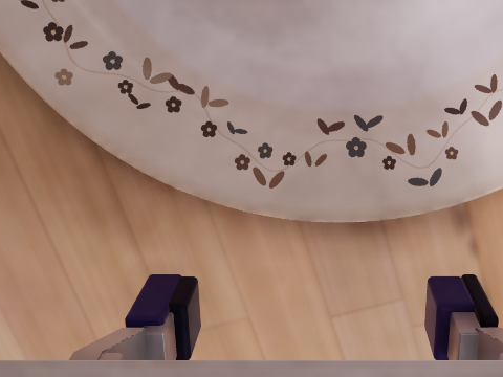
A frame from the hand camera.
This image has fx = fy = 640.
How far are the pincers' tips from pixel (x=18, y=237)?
12.7 centimetres
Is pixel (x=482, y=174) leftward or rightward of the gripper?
Right
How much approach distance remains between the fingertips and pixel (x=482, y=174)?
1.7 centimetres
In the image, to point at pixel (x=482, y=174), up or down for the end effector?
Up
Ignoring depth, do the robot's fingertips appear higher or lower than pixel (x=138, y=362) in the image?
Higher
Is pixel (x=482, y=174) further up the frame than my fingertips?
Yes
